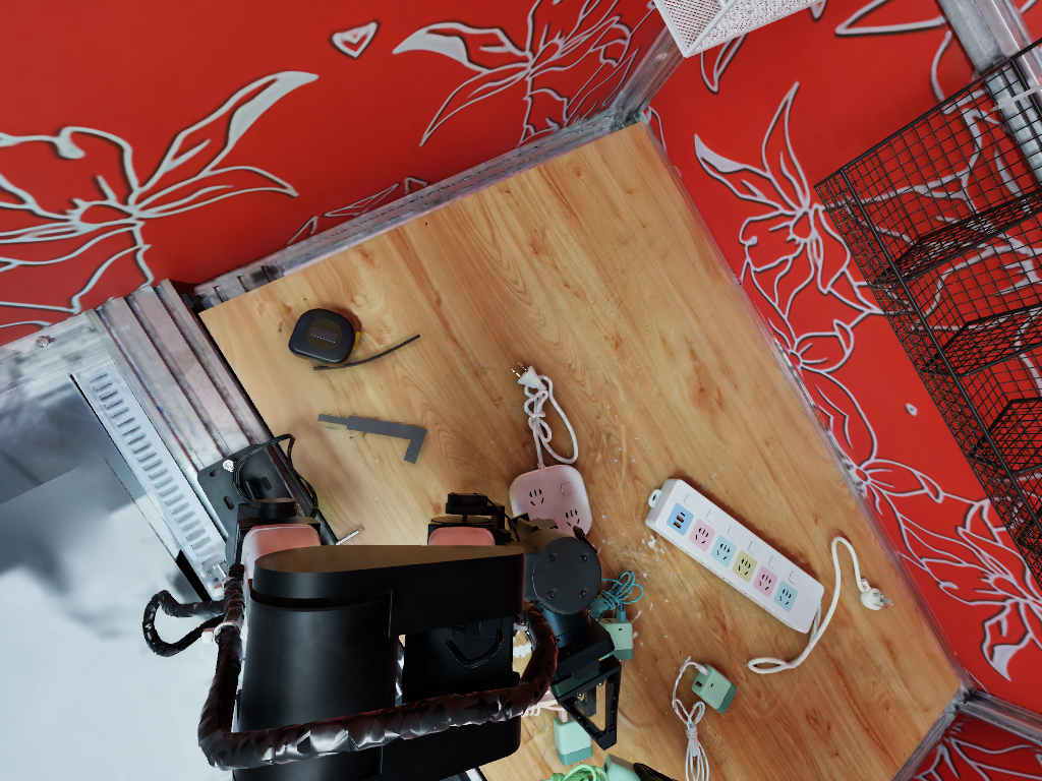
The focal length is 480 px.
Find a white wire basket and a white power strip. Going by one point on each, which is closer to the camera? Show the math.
White wire basket: pixel (736, 25), depth ≈ 36.7 cm
White power strip: pixel (724, 541), depth ≈ 68.3 cm
Comparison: 36.7 < 68.3
Answer: white wire basket
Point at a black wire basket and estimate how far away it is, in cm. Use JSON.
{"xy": [1026, 85], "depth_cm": 41.5}
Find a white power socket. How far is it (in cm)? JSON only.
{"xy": [540, 488], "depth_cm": 61.2}
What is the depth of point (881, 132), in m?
0.551
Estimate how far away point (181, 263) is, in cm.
53.9
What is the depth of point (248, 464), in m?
0.529
